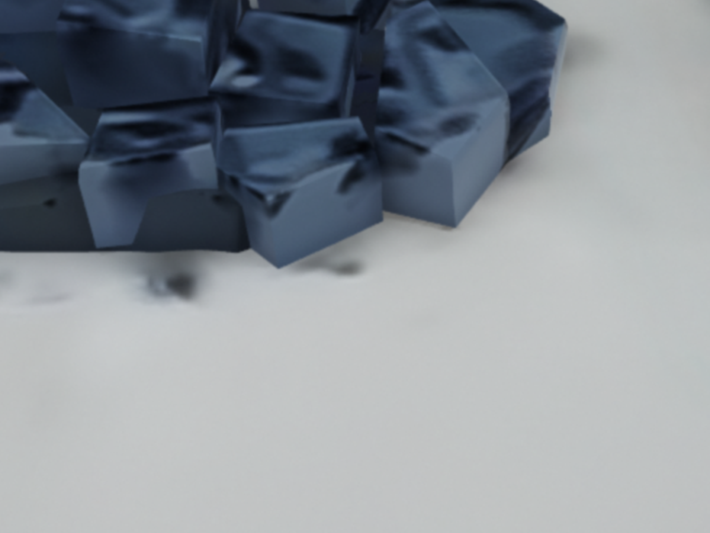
For this image, determine the depth of the spot at pixel (42, 25). No need to be exact.

Close to 18 inches.

Tell me the distance from the camera to the spot at pixel (83, 63). No need to be exact.

That's 18 inches.

I want to know how far the spot at pixel (427, 121) is from the camera. No need to be exact.

Looks like 17 inches.

Tell me how far into the scene the spot at pixel (331, 90) sits, measured from the camera. No need to be exact.

That's 18 inches.

Judge whether the spot at pixel (112, 208) lies more than 30 inches away from the camera.

No

Looking at this photo, what's the depth of the spot at pixel (112, 109)? No need to be exact.

Roughly 17 inches from the viewpoint.

What distance is the spot at pixel (86, 190) from the camera at? No need to be exact.

The camera is 17 inches from the spot at pixel (86, 190).

In the actual world, the spot at pixel (42, 25) is how far from the spot at pixel (427, 121)? No need to be exact.

Around 3 inches, point to point.

